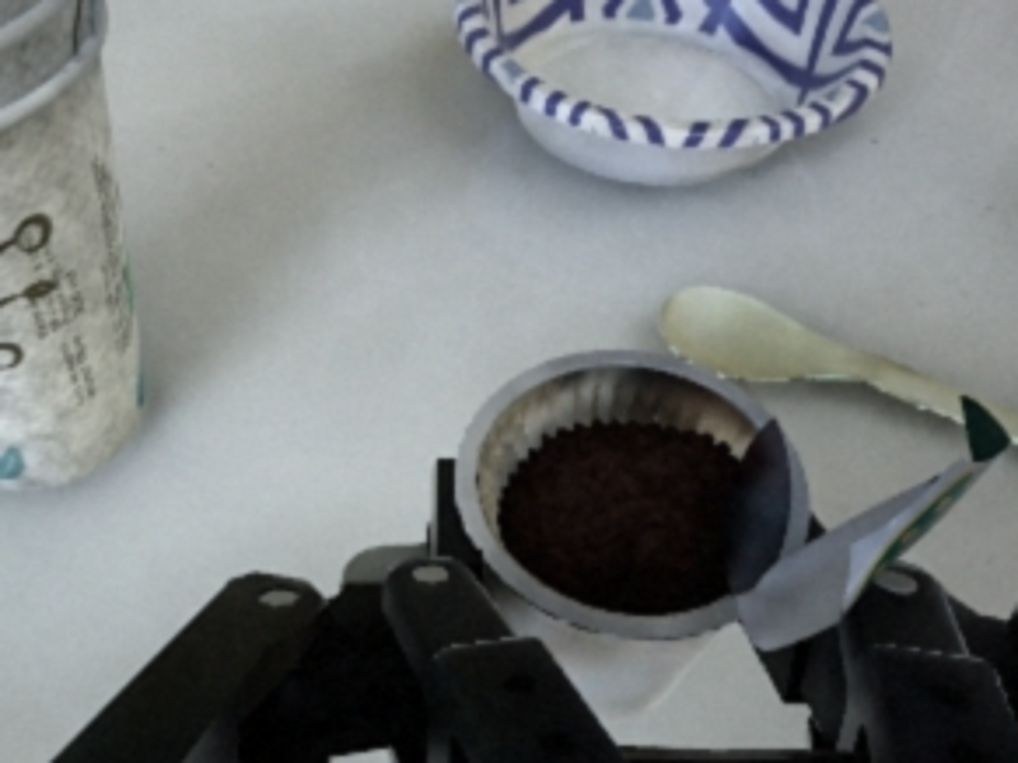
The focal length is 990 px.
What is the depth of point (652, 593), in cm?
14.0
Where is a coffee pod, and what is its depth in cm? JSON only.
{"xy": [680, 488], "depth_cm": 15.1}
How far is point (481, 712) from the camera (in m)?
0.091
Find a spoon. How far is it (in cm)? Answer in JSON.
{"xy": [760, 355], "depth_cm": 29.8}
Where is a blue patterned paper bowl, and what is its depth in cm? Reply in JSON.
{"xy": [645, 61], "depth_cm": 39.8}
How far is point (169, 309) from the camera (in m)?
0.316
